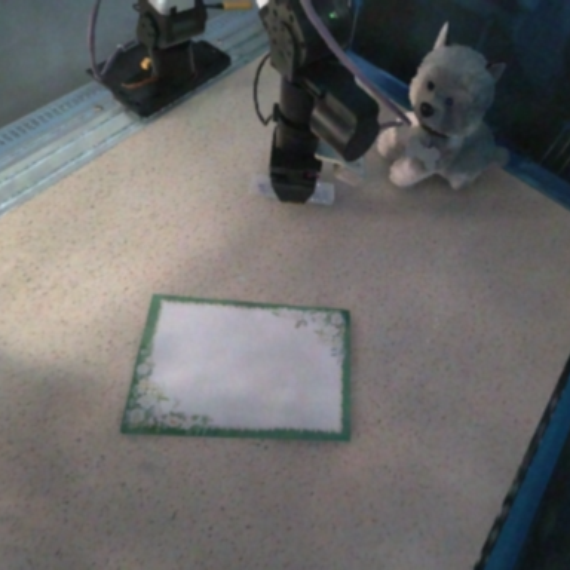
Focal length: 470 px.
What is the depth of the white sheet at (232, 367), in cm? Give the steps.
Real span ≈ 25.0 cm
Endpoints: (135, 364), (350, 372)
Span in pixels = sqrt((350 - 135)^2 + (372 - 364)^2) = 215 px
Depth = focal length * real span / span in pixels = 470 * 25.0 / 215 = 54.7 cm
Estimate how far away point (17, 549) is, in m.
0.434
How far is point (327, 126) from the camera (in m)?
0.511
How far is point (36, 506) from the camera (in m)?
0.453
